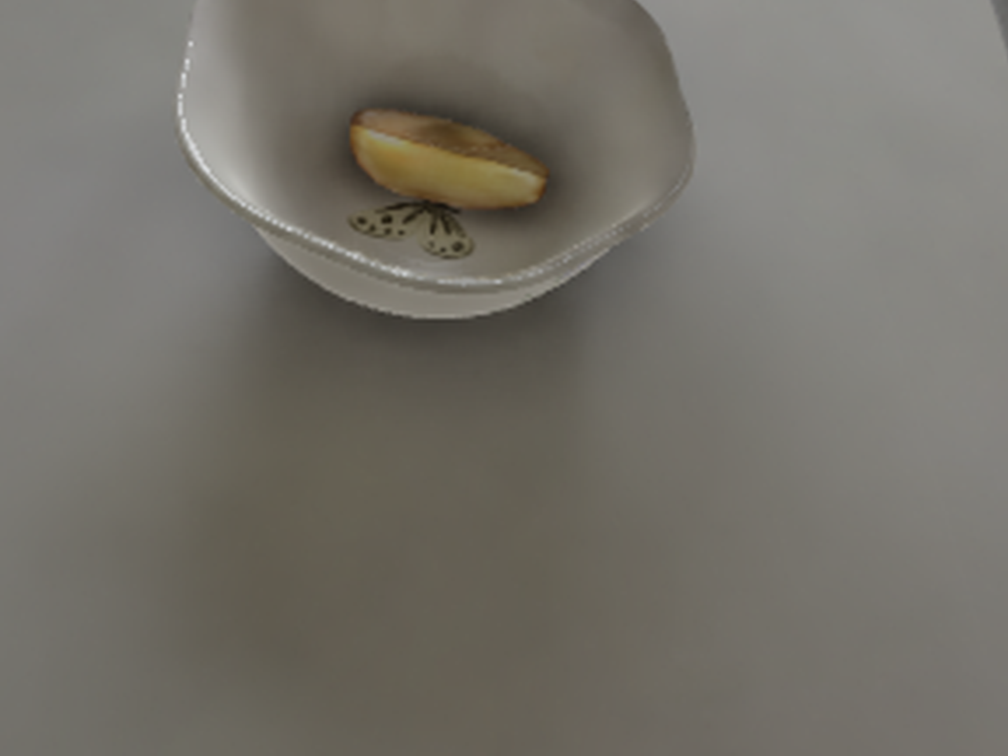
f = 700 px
Where along the depth axis is the apple slice @ column 421, row 152, counting from the camera?
A. 0.196 m
B. 0.042 m
C. 0.422 m
D. 0.091 m
Answer: A.
What would a ruler say the apple slice @ column 421, row 152 is, lengthwise?
A. 0.055 m
B. 0.083 m
C. 0.125 m
Answer: A.
How wide is the apple slice @ column 421, row 152 where the fingers would close on it?
A. 0.158 m
B. 0.025 m
C. 0.085 m
D. 0.046 m
Answer: B.
what is distance between the white bowl @ column 271, row 36 and the apple slice @ column 421, row 152
A. 0.047 m
B. 0.033 m
Answer: A.
